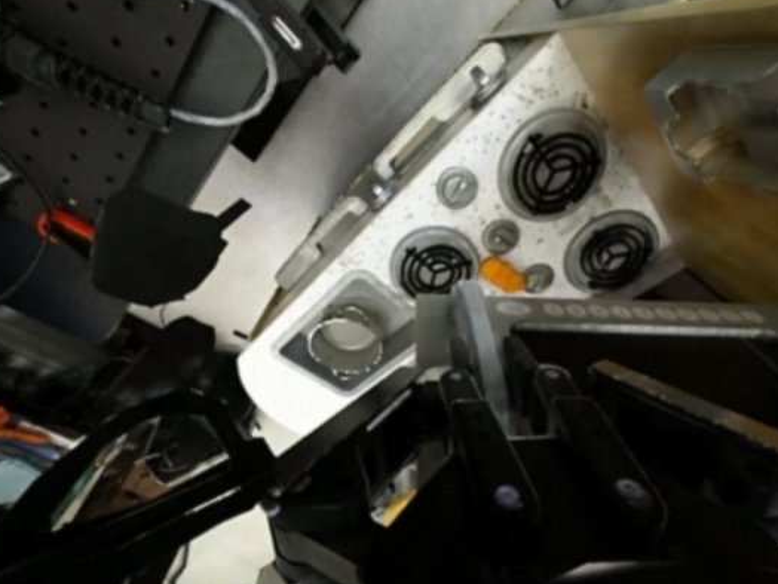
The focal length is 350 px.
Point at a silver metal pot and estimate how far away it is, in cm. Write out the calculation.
Pixel: (342, 329)
Edge pixels: (320, 318), (377, 362)
Size in the image = √((377 - 320)² + (362 - 318)²) = 72 px
True size ≈ 13.4 cm
Depth = focal length × true size / size in the image = 350 × 13.4 / 72 = 65.1 cm
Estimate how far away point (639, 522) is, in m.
0.066
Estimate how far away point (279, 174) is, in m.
0.970
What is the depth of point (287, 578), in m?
0.082
